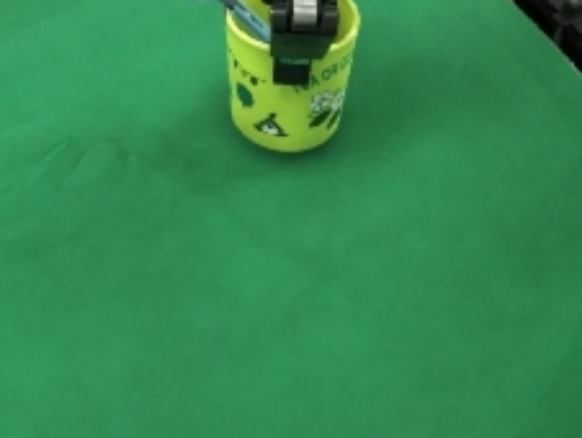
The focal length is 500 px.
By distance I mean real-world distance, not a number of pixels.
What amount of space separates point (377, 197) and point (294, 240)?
7.1 cm

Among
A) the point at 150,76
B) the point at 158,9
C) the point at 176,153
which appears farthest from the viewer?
the point at 158,9

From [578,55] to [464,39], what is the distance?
16.6 cm

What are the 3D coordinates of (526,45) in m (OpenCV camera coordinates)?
(0.251, -0.173, 0.464)

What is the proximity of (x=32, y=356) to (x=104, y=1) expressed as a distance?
1.178ft

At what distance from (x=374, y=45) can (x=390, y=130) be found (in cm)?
10.1

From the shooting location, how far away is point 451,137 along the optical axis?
387 mm

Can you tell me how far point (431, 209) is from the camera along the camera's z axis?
0.35 metres

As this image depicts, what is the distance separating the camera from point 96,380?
27.3 centimetres

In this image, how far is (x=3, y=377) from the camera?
0.26 metres

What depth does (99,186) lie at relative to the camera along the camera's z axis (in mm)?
341

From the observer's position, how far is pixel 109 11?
1.451 feet

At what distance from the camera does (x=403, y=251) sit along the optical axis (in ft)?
1.10

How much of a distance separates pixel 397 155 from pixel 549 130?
0.16m

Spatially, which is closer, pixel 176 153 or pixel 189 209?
pixel 189 209

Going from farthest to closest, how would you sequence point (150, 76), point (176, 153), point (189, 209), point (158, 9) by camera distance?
point (158, 9), point (150, 76), point (176, 153), point (189, 209)

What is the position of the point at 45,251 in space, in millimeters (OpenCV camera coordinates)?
(-166, 22, 312)

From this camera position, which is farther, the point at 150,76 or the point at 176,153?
the point at 150,76

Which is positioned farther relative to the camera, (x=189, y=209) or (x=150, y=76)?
(x=150, y=76)

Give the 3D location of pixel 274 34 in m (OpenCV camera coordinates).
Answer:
(-0.004, -0.073, 0.193)

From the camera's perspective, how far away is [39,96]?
0.38 meters

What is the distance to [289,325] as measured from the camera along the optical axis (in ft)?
0.99

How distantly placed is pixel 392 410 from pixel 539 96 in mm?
316
